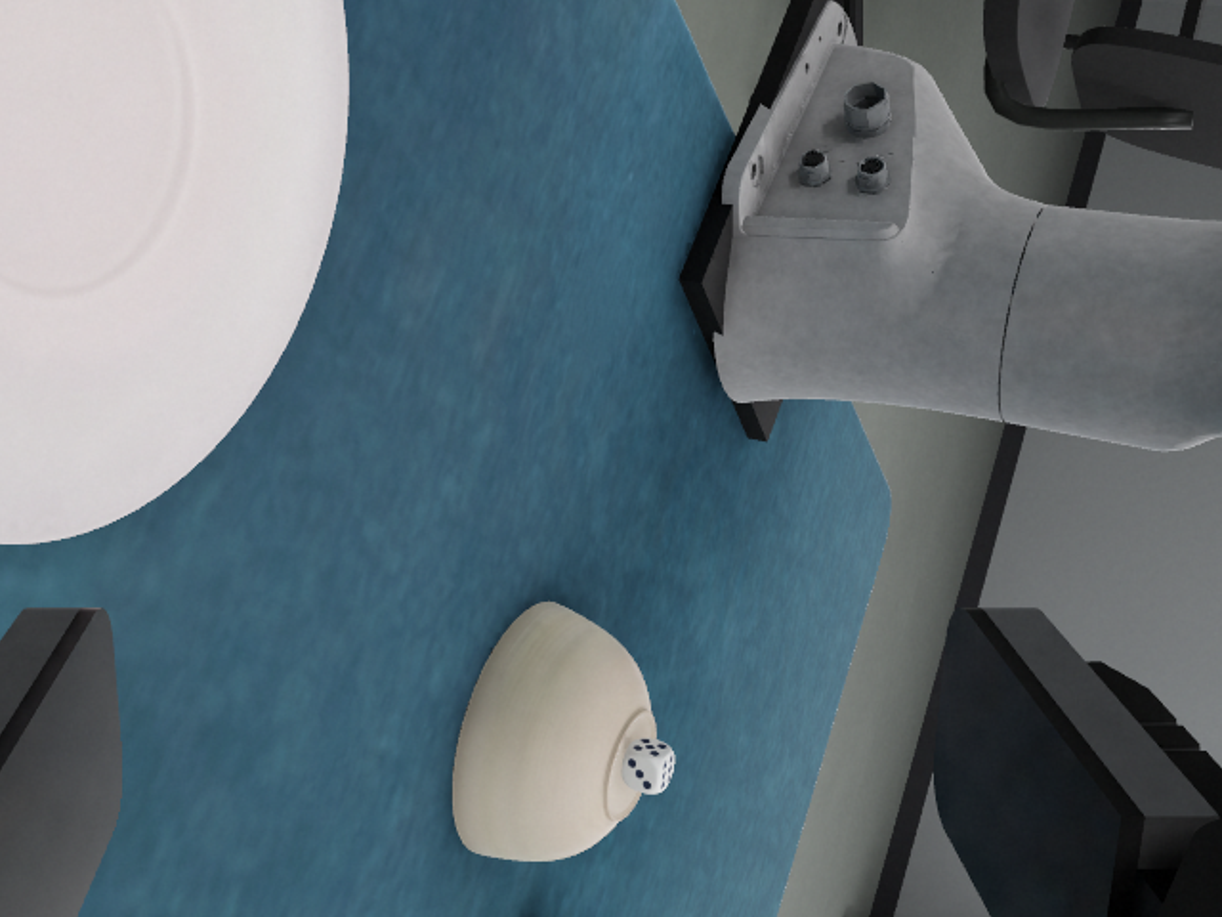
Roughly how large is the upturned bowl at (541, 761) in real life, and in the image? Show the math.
True span ~ 10.5 cm
Opposite edges: (524, 861), (588, 621)
Span in pixels = sqrt((588 - 524)**2 + (861 - 621)**2) = 248 px
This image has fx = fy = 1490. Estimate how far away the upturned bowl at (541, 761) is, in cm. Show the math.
Depth = focal length * true span / span in pixels = 1490 * 10.5 / 248 = 63.1 cm
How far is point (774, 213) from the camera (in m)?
0.745
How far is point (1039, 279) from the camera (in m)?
0.694
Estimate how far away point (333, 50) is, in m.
0.429
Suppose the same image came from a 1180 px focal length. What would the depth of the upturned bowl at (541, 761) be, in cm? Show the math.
Depth = focal length * true span / span in pixels = 1180 * 10.5 / 248 = 50.0 cm
